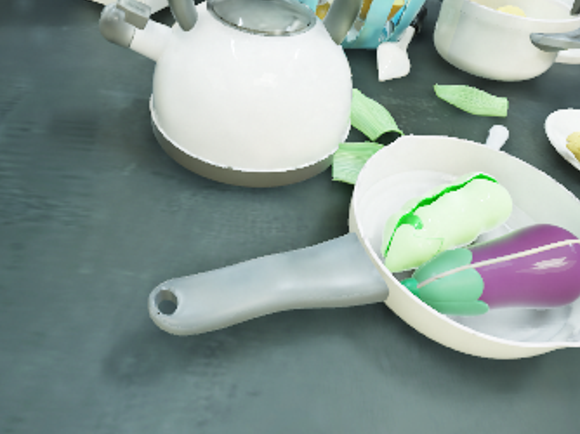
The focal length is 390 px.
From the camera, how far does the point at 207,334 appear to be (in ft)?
0.517

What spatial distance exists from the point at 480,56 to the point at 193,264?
0.961 ft

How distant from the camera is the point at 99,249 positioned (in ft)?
0.574

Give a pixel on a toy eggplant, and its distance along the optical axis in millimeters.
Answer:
[492, 282], 157 millimeters

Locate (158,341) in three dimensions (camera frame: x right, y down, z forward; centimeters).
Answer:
(-5.1, 4.8, 15.3)

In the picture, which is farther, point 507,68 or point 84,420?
point 507,68

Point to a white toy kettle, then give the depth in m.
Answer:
(275, 108), 0.186 m

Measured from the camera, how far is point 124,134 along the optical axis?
226 millimetres

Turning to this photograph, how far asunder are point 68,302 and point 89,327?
0.015 m

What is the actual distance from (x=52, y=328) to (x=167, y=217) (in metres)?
0.067

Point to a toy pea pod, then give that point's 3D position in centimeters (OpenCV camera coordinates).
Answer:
(478, 197), at (9.1, -1.0, 18.8)

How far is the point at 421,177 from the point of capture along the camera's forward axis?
0.737 ft

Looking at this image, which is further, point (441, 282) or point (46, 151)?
point (46, 151)

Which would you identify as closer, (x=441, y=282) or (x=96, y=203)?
(x=441, y=282)

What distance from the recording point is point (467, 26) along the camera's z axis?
0.313 meters

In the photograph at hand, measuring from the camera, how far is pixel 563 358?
6.90 inches

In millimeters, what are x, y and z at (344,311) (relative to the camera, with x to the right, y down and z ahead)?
(24, 42, 174)

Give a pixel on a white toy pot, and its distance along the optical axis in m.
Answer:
(516, 47), 0.305 m

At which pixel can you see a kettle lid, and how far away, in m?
[268,16], 0.185 m

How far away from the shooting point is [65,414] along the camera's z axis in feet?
0.436

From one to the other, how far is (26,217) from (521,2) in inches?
17.50

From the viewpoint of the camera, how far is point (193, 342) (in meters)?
0.155
